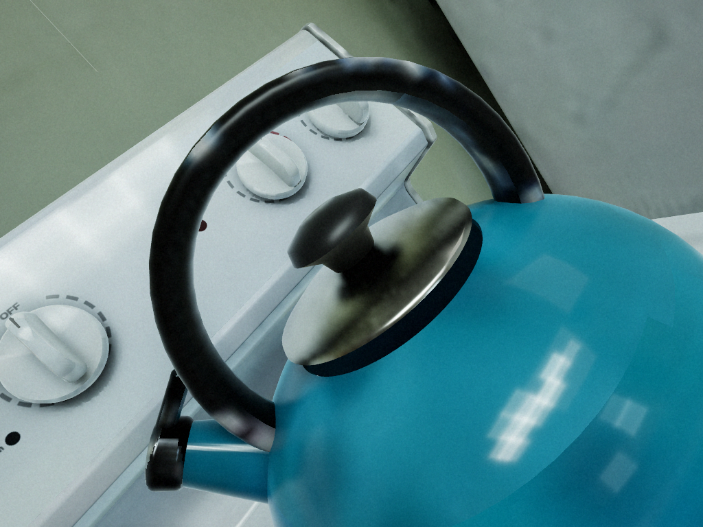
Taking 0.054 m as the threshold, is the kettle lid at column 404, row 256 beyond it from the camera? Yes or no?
yes
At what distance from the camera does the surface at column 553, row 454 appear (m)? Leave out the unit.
0.089
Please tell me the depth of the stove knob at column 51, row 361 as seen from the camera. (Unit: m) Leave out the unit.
0.186
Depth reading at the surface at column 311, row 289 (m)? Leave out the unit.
0.168
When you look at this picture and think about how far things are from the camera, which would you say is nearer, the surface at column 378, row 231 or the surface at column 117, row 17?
surface at column 378, row 231
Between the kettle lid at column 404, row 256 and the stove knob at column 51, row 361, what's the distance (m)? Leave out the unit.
0.173
